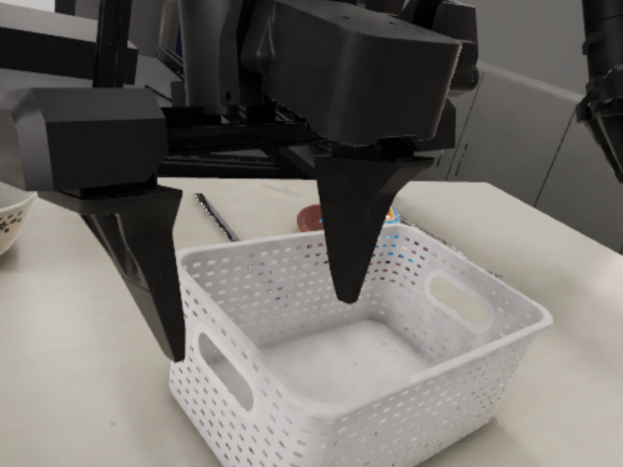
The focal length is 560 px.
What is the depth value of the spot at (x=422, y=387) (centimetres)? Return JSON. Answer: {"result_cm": 28.3}
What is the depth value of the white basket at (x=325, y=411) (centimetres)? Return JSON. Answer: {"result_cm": 23.4}
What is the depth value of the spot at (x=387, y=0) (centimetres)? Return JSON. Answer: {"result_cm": 71.3}
